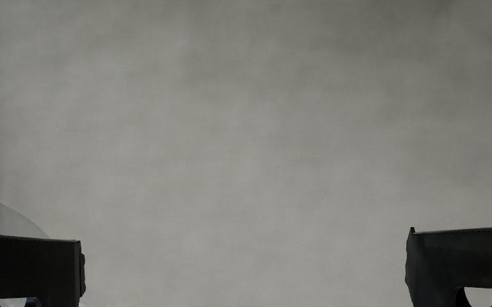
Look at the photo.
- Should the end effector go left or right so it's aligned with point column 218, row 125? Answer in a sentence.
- With respect to the fingers, point column 218, row 125 is located on the left.
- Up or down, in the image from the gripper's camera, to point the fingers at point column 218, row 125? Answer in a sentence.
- From the wrist cam's viewpoint, getting the tool on point column 218, row 125 means going up.
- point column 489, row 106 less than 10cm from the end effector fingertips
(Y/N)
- N.
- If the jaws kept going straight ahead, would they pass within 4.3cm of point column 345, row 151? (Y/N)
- N.
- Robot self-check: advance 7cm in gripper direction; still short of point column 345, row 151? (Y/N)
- Y.
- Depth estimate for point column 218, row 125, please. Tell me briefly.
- From the lens, point column 218, row 125 is about 23.2cm away.
